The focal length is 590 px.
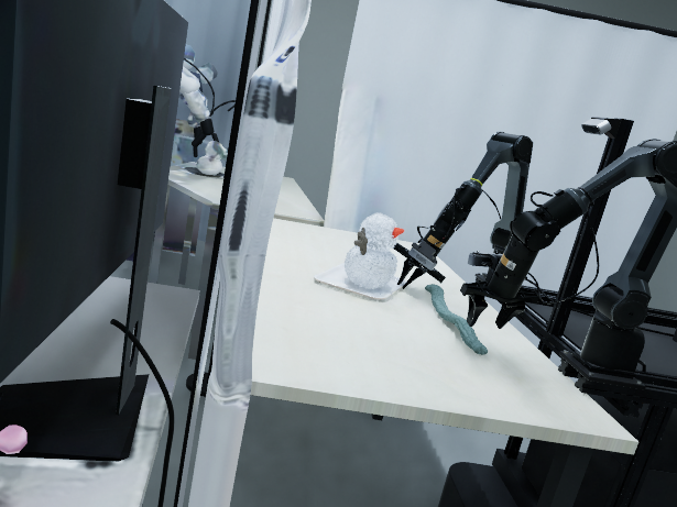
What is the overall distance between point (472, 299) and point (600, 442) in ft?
1.125

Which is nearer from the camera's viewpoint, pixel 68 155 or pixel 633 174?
pixel 68 155

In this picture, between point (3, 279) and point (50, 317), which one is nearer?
point (3, 279)

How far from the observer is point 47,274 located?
0.489m

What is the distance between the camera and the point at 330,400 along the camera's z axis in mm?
940

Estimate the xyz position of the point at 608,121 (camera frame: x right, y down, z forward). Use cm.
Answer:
(59.0, -29.0, 137.5)

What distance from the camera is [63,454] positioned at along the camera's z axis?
63.5cm

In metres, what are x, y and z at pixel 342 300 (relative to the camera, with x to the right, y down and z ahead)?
(0.008, 0.117, 1.430)

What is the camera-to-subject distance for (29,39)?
382mm

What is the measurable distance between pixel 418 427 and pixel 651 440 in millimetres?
1236

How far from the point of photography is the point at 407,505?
192.1cm

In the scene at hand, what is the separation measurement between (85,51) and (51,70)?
0.252 ft

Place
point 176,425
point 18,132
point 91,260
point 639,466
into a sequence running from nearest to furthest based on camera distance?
point 18,132 < point 91,260 < point 639,466 < point 176,425

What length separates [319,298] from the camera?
1408 millimetres

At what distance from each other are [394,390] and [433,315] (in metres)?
0.499

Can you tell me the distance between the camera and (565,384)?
3.949 feet

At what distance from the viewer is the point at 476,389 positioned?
1.080 metres
